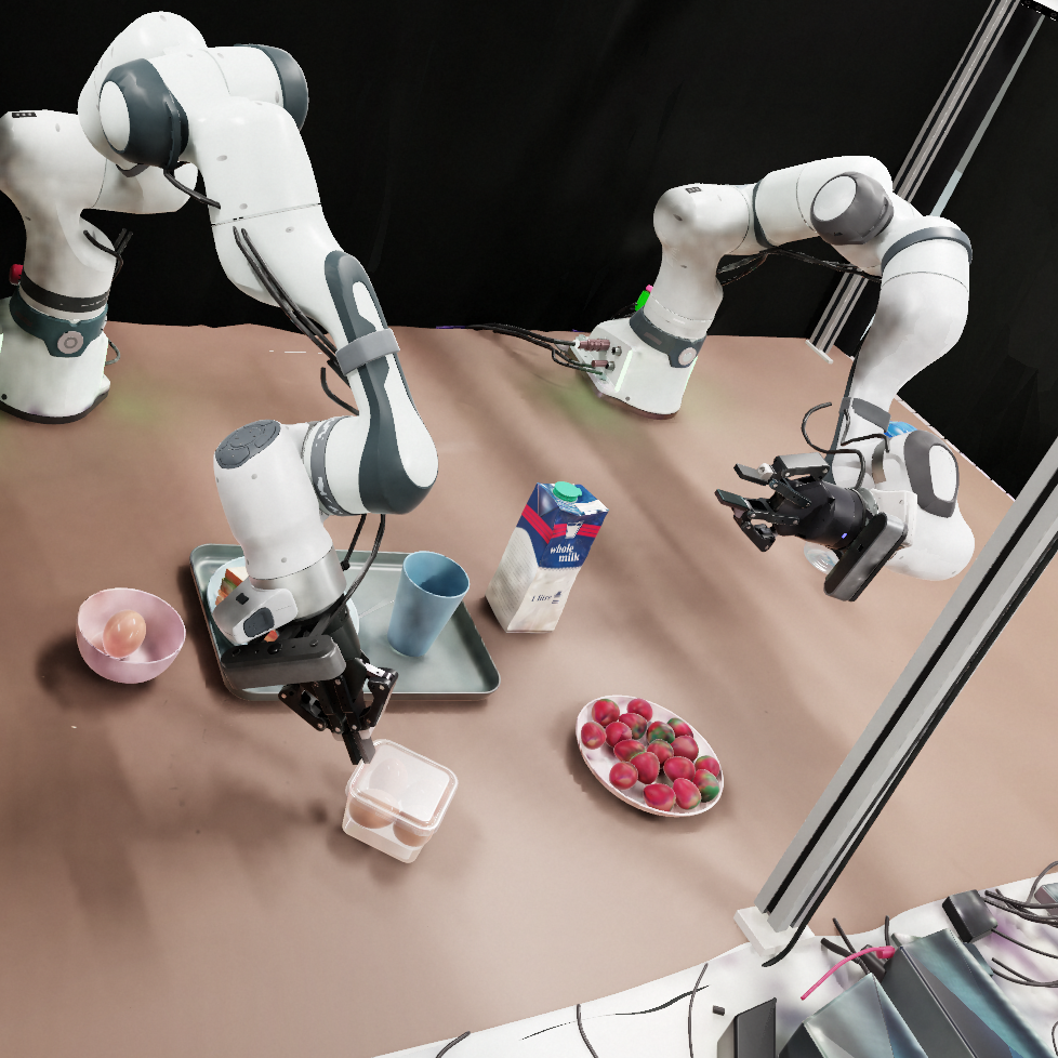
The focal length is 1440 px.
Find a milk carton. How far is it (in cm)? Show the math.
Location: (552, 526)
Endpoints: (508, 542), (577, 574)
Span in the image = sqrt((577 - 508)^2 + (574 - 542)^2) = 76 px
Real span ≈ 9.6 cm
Distance = focal length * real span / span in the image = 1440 * 9.6 / 76 = 181.9 cm
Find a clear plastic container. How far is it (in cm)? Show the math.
Location: (387, 841)
Endpoints: (344, 815), (419, 851)
Span in the image = sqrt((419 - 344)^2 + (851 - 815)^2) = 83 px
Real span ≈ 8.3 cm
Distance = focal length * real span / span in the image = 1440 * 8.3 / 83 = 144.0 cm
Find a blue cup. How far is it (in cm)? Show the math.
Location: (437, 579)
Endpoints: (417, 656), (440, 555)
Span in the image = sqrt((440 - 417)^2 + (656 - 555)^2) = 104 px
Real span ≈ 12.3 cm
Distance = focal length * real span / span in the image = 1440 * 12.3 / 104 = 170.3 cm
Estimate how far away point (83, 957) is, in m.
1.248
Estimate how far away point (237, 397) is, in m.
2.080
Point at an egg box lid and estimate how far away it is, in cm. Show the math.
Location: (407, 785)
Endpoints: (356, 767), (445, 811)
Span in the image = sqrt((445 - 356)^2 + (811 - 767)^2) = 99 px
Real span ≈ 9.9 cm
Distance = focal length * real span / span in the image = 1440 * 9.9 / 99 = 144.0 cm
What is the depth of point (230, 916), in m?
1.331
